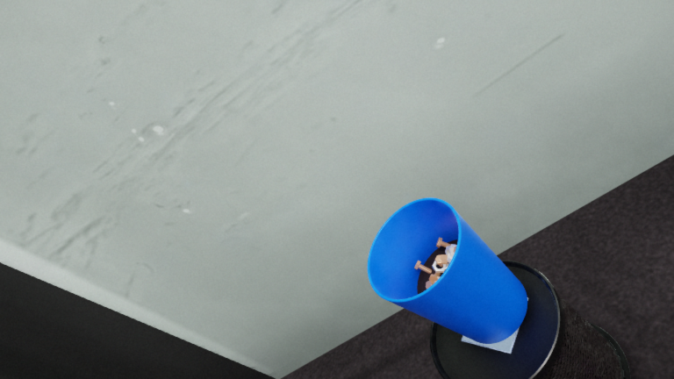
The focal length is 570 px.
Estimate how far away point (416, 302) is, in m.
0.283
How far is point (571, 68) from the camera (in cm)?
67.7
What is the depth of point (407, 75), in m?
0.667
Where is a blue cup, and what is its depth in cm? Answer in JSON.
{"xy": [465, 289], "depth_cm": 28.6}
